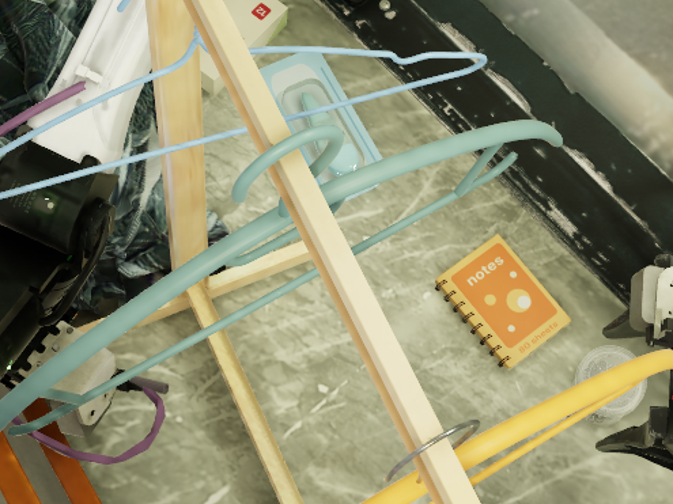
**Which lies at the greater depth: the orange spiral notebook located at (505, 306) or the wooden clothes rack located at (298, 200)? Tell me briefly.**
The orange spiral notebook is more distant.

**Which lies at the greater depth: the orange hanger located at (609, 383) or the blue wire hanger located at (144, 155)? Tell me briefly.**
The blue wire hanger is more distant.

**how wide the orange spiral notebook located at (505, 306) is? Report lengths in inches. Tell me briefly.**
It measures about 4.1 inches.

